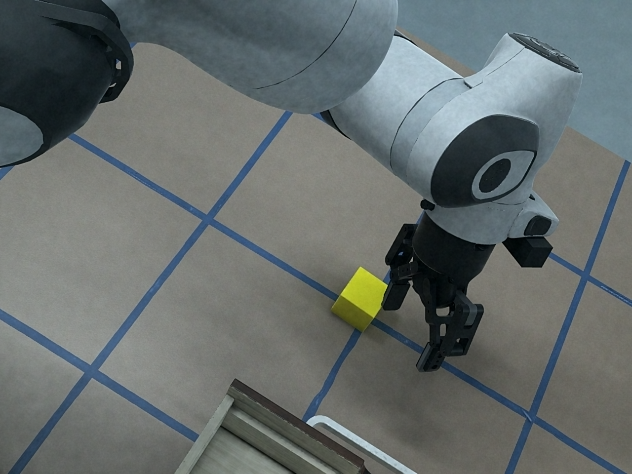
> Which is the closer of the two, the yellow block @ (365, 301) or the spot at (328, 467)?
spot at (328, 467)
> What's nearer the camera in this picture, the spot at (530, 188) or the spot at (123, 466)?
spot at (530, 188)
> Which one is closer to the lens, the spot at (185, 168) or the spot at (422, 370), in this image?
spot at (422, 370)
